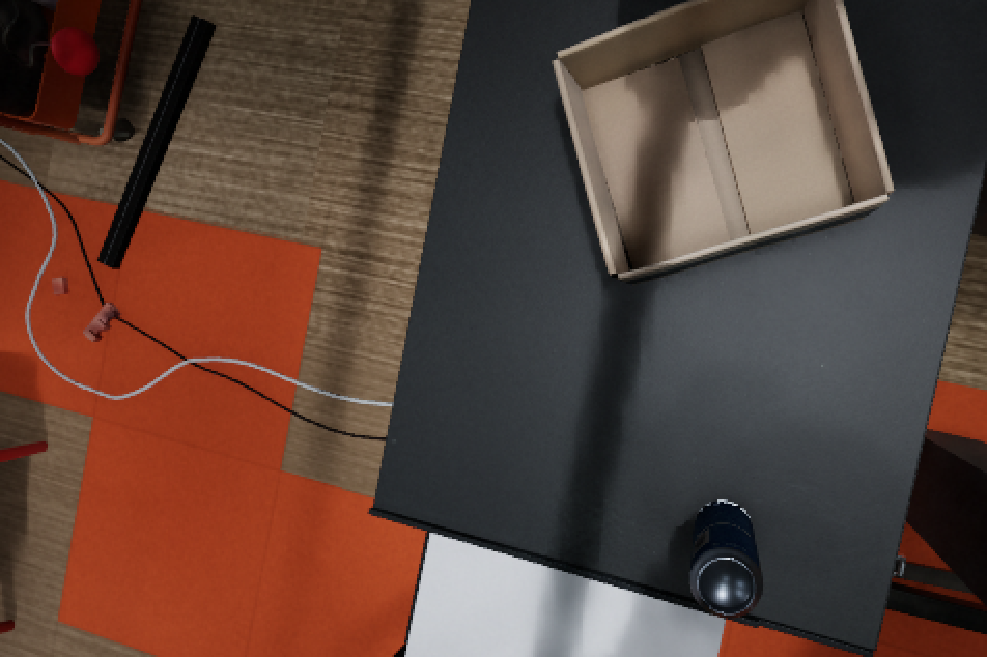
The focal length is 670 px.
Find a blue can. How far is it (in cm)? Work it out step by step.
Pixel: (730, 527)
Edge pixels: (690, 558), (758, 558)
Size in the image = 758 - 690 = 68 px
True size ≈ 4.9 cm
Distance from the camera = focal length × true size / size in the image = 670 × 4.9 / 68 = 48.3 cm
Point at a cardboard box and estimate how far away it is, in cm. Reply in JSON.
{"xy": [766, 59], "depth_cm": 59.3}
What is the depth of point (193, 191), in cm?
152.4
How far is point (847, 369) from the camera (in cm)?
59.3
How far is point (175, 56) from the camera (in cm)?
153.2
